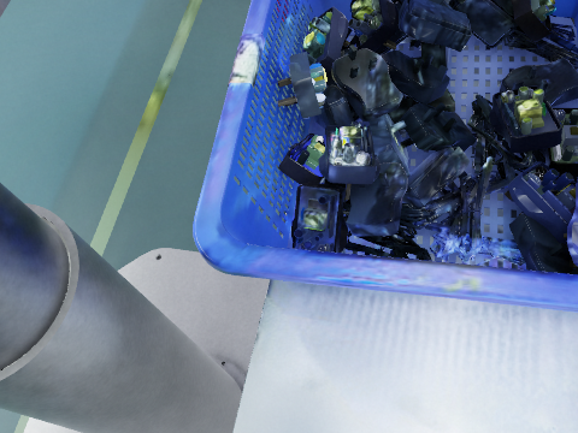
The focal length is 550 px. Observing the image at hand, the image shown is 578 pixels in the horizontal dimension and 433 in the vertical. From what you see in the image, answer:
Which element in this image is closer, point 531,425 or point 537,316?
point 531,425

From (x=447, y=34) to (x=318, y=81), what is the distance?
14.4 cm

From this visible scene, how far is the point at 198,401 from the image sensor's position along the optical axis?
684 millimetres

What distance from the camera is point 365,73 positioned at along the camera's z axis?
57.1cm

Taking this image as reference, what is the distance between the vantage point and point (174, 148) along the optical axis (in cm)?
168.1

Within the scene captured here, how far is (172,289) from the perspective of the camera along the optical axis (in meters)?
1.038

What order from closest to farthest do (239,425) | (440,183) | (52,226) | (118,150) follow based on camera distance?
(52,226) < (239,425) < (440,183) < (118,150)

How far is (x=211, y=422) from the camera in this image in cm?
75.0

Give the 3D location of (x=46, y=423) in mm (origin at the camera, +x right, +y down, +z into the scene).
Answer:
(-425, 364, 951)

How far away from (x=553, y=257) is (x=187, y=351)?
40.4cm

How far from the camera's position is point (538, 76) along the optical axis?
23.82 inches

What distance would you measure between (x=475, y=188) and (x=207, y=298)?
60.1 cm

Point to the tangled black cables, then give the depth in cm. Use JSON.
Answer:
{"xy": [481, 153], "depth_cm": 56.1}

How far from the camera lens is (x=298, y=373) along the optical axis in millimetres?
522

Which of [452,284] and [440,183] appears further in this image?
[440,183]

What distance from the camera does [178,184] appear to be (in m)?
1.613

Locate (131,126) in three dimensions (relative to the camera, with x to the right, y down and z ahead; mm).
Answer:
(-503, -287, 1751)

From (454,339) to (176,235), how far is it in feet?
3.672
